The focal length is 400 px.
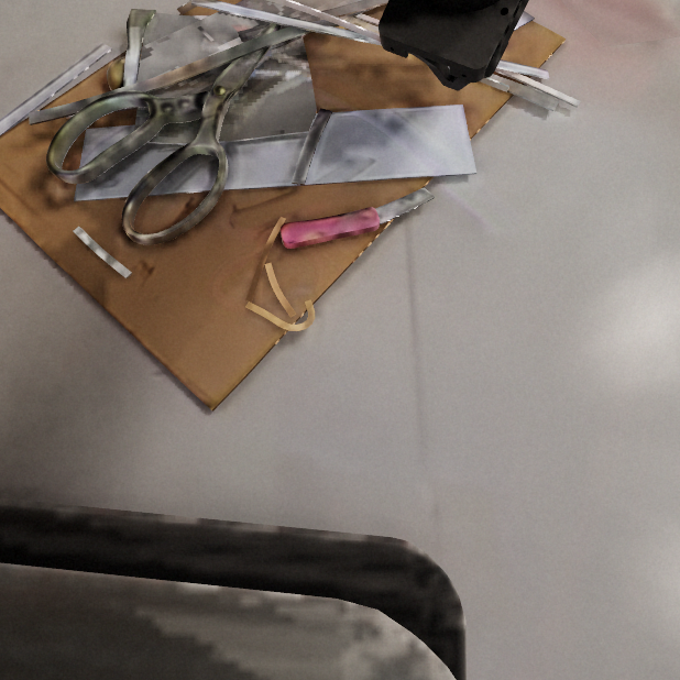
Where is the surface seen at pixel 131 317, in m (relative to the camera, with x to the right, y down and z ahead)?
(-0.138, -0.015, 0.264)

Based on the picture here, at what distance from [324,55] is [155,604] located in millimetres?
399

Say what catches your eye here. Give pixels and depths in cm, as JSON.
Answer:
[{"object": "brown cardboard sheet", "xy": [209, 318], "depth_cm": 26.3}, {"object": "long narrow strip", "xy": [365, 33], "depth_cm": 31.8}, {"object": "grey scissors", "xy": [183, 106], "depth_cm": 29.8}, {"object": "pink utility knife", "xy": [324, 230], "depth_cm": 27.6}]

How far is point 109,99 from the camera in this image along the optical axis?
29.4 cm

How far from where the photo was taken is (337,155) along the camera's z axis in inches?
12.00

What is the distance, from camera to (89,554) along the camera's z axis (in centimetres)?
13.7

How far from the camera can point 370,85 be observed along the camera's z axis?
331mm

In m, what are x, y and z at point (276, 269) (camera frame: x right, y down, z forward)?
(-0.044, -0.049, 0.275)

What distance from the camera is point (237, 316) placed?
0.865 ft

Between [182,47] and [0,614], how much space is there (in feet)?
1.269

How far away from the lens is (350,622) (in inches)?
3.41

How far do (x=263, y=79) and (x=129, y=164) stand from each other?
129 millimetres

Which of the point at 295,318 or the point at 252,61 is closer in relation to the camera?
the point at 295,318

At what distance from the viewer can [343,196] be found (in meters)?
0.294

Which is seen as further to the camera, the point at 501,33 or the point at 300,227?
the point at 300,227

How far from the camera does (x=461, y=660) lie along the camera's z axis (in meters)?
0.130

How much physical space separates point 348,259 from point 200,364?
12.0 cm

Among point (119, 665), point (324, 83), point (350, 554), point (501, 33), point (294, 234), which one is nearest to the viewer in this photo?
point (119, 665)
